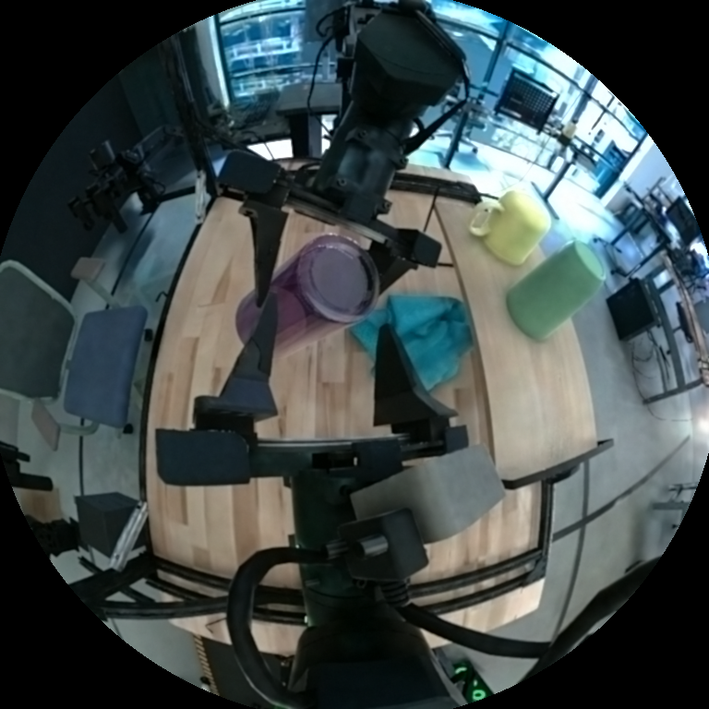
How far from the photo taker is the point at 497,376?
0.814 feet

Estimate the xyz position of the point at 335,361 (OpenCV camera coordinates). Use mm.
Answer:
(-30, 11, 398)

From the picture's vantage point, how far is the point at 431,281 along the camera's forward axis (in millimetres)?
462

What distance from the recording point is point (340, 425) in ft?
1.199

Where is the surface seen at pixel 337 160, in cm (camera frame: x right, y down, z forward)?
(-1.2, -13.4, 13.9)

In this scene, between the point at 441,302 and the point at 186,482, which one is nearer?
the point at 186,482

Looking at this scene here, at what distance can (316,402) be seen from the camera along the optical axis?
37.4 centimetres

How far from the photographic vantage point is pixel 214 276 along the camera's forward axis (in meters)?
0.442

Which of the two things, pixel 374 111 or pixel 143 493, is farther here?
pixel 143 493

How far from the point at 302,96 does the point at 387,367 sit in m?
1.098

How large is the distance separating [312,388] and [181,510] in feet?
1.043

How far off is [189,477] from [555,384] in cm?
35.9

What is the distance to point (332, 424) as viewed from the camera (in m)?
0.365

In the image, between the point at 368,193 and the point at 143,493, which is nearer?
the point at 368,193

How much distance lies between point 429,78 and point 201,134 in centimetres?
59.4

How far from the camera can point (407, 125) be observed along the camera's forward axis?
13.5 centimetres

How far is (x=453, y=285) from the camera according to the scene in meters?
0.463
